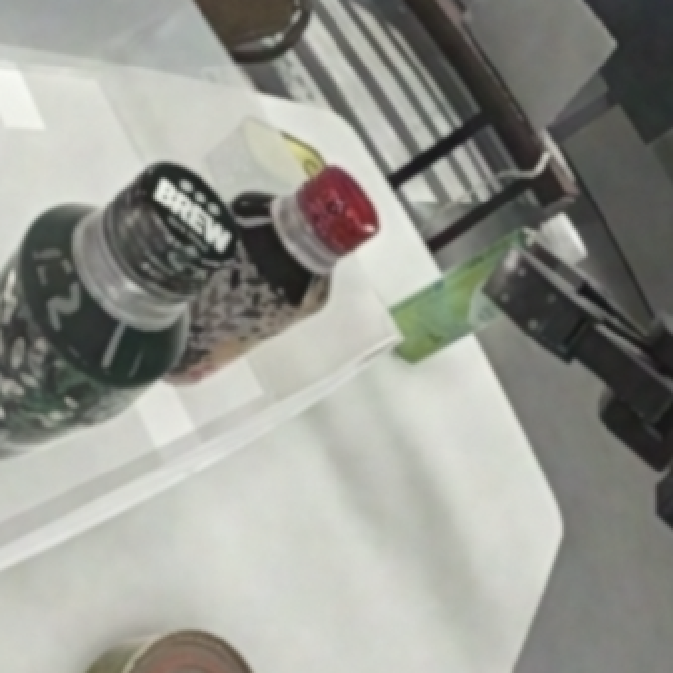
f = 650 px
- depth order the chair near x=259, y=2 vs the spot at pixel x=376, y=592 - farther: the chair near x=259, y=2
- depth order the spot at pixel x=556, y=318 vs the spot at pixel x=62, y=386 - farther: the spot at pixel x=556, y=318
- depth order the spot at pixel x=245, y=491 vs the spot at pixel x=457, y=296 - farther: the spot at pixel x=457, y=296
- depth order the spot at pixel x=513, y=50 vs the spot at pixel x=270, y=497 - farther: the spot at pixel x=513, y=50
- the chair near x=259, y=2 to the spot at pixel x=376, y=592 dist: 1229mm
